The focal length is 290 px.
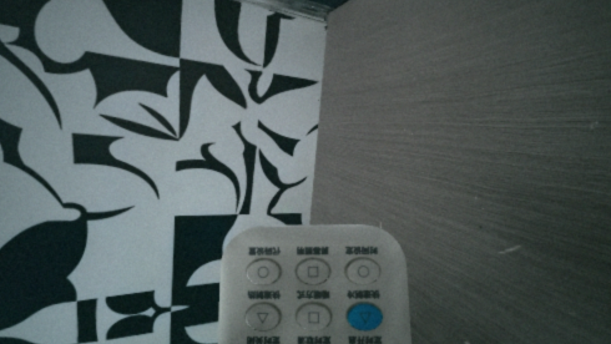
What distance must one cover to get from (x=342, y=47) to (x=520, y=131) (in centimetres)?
37.5

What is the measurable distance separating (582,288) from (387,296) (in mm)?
254

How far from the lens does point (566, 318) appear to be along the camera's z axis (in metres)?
0.236

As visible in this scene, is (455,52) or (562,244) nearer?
(562,244)

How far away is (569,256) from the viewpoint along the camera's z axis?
0.772 feet

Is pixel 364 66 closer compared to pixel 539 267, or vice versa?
pixel 539 267

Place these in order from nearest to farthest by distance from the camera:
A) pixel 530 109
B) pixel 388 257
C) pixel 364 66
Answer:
pixel 388 257 → pixel 530 109 → pixel 364 66

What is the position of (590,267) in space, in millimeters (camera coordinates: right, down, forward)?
(217, 72, 223)

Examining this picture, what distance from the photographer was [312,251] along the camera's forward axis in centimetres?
7.6

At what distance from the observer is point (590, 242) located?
22.4 cm

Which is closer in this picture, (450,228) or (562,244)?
(562,244)

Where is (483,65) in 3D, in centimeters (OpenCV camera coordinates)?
(18.5, -11.1, 30.5)

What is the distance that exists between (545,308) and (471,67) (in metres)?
0.239

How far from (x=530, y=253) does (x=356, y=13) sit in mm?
456

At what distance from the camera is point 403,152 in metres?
0.407

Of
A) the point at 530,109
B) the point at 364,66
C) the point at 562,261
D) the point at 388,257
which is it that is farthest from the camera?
the point at 364,66

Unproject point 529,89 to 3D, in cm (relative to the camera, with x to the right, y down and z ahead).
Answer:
(20.2, -7.5, 26.5)

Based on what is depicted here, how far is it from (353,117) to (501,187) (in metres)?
0.281

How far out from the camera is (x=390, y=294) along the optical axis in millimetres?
74

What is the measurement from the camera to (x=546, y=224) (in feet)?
0.820

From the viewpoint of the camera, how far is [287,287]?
7.5cm

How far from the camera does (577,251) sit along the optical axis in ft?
0.756

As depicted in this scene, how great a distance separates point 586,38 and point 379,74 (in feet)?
0.838
